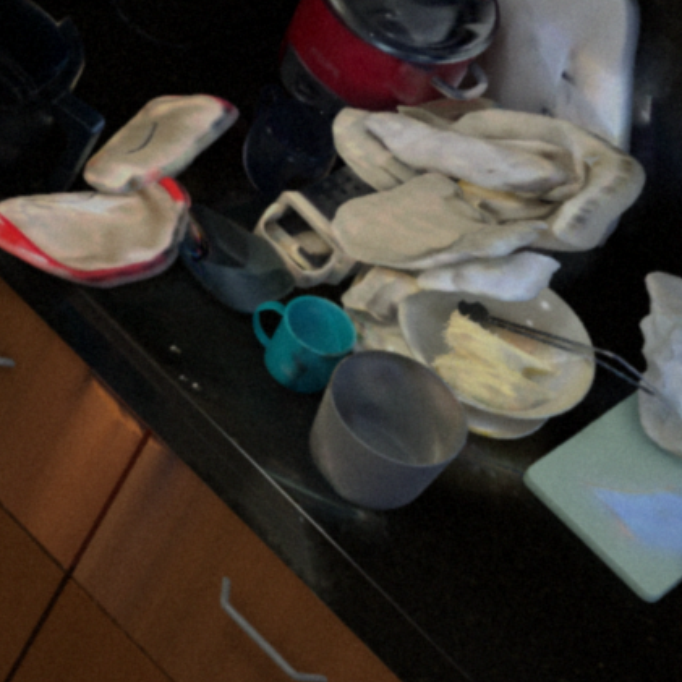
Input: The teal mug near [303, 368] is how far from pixel [109, 187]?
Options: 0.27 metres | 0.13 metres | 0.57 metres
Output: 0.27 metres
Input: In this picture, how far from the camera is the teal mug near [303, 368]?
Options: 7.40 metres | 2.07 metres | 3.92 metres
Output: 3.92 metres
Input: How far into the scene is pixel [89, 164], counting from the camera?
Options: 3.99 metres | 7.11 metres
Output: 3.99 metres
